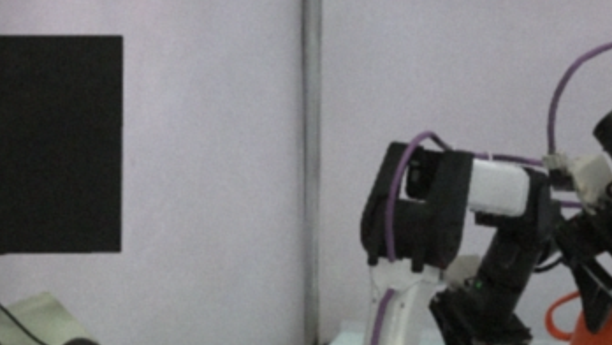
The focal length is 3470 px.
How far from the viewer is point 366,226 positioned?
11.988 ft

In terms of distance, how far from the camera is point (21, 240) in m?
3.235

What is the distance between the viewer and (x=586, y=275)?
12.049 feet

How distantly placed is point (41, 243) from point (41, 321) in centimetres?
12.9

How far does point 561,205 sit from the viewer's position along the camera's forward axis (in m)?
4.012

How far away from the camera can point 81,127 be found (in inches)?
127.24

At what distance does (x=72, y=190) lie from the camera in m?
3.238

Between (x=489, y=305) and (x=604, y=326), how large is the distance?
0.246 metres

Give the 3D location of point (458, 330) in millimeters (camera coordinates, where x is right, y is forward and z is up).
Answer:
(173, 3937, -179)

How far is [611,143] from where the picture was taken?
11.873 ft

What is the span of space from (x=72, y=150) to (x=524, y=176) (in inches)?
29.51

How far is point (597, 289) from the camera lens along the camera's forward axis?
3.670 meters

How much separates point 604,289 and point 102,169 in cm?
65.1

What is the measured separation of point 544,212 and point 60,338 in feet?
2.438

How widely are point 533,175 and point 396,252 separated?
0.263 metres

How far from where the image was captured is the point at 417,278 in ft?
11.898

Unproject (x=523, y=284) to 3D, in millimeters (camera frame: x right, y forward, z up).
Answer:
(245, 3905, -126)

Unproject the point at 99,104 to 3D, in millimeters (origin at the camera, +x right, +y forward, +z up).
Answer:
(-192, 3232, 63)
